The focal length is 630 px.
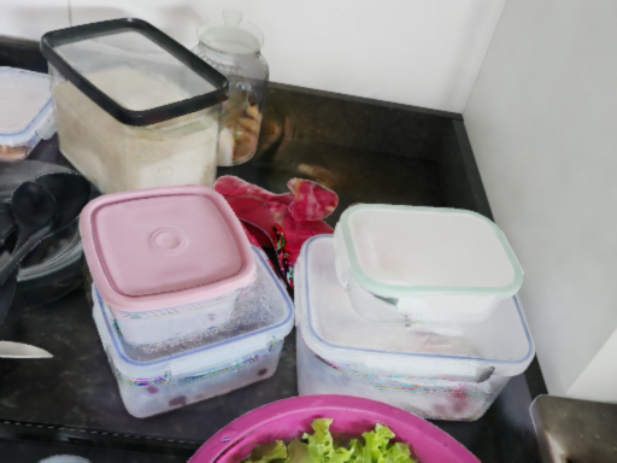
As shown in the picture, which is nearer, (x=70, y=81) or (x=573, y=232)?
(x=573, y=232)

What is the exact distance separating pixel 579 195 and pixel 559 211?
1.44 inches

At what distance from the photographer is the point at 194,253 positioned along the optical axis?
1.811 feet

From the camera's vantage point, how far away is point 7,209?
2.527 feet

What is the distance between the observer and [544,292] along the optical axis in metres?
0.653

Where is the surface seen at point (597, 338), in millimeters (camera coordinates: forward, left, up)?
(547, -251, -93)

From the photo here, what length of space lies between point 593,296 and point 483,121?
40.3 cm

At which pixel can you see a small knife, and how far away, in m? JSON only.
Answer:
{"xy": [6, 346], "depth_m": 0.483}

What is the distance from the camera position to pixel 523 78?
784 mm

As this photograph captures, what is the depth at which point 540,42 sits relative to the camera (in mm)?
750

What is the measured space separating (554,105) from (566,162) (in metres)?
0.081

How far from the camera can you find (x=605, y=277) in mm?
547

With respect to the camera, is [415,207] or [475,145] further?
[475,145]

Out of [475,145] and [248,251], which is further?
[475,145]

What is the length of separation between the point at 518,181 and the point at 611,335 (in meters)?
0.270

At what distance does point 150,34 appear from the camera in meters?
0.857

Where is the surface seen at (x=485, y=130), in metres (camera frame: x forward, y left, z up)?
(0.892, -0.250, 0.143)

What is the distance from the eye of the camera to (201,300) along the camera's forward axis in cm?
51.9
